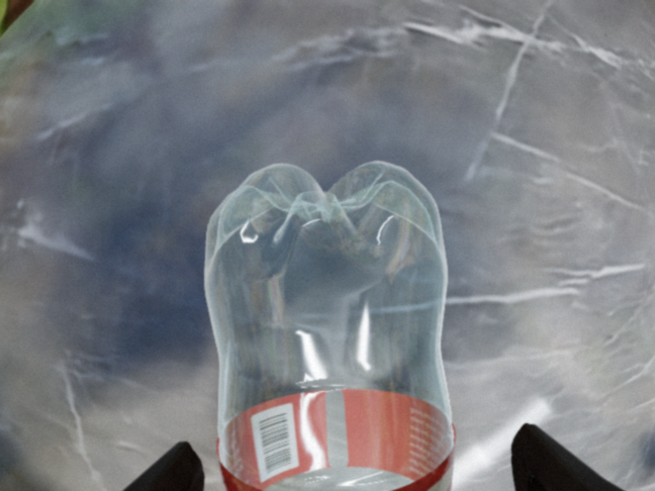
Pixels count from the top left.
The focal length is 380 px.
In the end effector's frame, what displacement reaches point (643, 438)? I need it in millimetres. Number only. Positive means left and up and forward. Answer: -142, -37, +19
Left or right: where is point (580, 176) relative to the jaws? Answer: right
If you want to line up with point (69, 377), is it a left or a right move? Answer: left
How far ahead of your fingertips is point (580, 176), counting only the way the gripper faces? I need it in millimetres. Number only. Answer: 61
How much more must the gripper move forward for its fingers to be level with point (69, 377)? I need it in millimetres. Number only. Answer: 28
